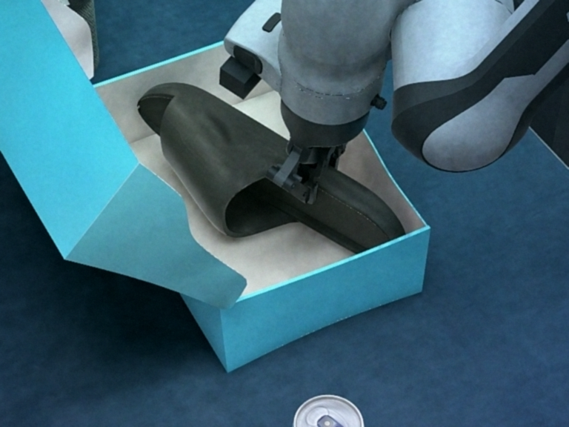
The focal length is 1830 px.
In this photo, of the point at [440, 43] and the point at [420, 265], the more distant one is the point at [420, 265].
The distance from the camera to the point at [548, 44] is 127cm.
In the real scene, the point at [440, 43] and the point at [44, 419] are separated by 49cm, point to point.
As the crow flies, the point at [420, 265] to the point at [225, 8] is 41cm.
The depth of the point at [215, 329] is 158cm.
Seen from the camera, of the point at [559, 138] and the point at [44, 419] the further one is the point at [559, 138].
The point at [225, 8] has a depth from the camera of 189cm.
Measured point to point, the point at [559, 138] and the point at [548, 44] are 68cm apart.
